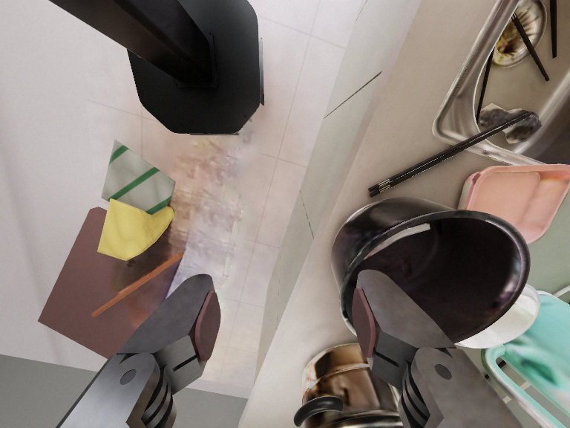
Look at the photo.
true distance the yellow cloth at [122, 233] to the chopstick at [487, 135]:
56 inches
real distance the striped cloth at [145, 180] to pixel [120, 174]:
6 inches
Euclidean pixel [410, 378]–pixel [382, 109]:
12 inches
